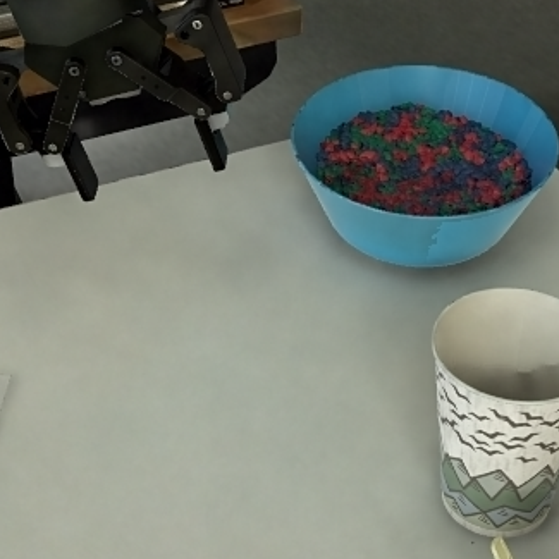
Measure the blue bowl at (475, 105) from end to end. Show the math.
Actual size ≈ 16.7 cm
Endpoints: (301, 165), (555, 165)
Size in the image = 555 − 301 = 254 px
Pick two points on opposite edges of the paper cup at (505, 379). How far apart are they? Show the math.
Actual size ≈ 13.2 cm
Endpoints: (454, 517), (539, 290)
Size in the image = √((539 − 454)² + (517 − 290)²) = 242 px
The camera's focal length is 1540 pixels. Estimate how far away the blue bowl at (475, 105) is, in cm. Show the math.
Distance = focal length × actual size ÷ size in the image = 1540 × 16.7 ÷ 254 = 101.3 cm
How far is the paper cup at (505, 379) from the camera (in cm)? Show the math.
Distance = focal length × actual size ÷ size in the image = 1540 × 13.2 ÷ 242 = 84.0 cm
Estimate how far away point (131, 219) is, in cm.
105.2
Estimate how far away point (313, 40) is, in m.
2.683
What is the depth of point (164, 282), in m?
0.999
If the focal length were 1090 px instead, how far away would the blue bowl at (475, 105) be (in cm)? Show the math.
Distance = focal length × actual size ÷ size in the image = 1090 × 16.7 ÷ 254 = 71.7 cm
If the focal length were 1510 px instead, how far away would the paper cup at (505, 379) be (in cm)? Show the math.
Distance = focal length × actual size ÷ size in the image = 1510 × 13.2 ÷ 242 = 82.4 cm
